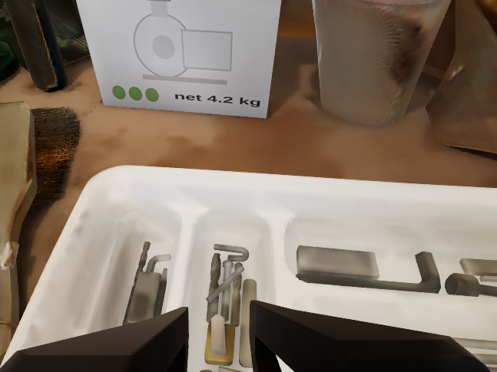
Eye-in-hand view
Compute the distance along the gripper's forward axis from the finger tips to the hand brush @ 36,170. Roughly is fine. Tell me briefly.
About 8 inches.
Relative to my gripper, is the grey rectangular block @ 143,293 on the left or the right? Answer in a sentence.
That's left.
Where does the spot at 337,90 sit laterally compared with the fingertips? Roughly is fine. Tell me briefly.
Roughly 6 inches to the right for the spot at 337,90.
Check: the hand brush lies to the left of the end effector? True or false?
true
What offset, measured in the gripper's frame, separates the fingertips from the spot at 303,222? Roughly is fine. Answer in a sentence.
Travel 3 inches to the right, 0 inches up and 6 inches forward.
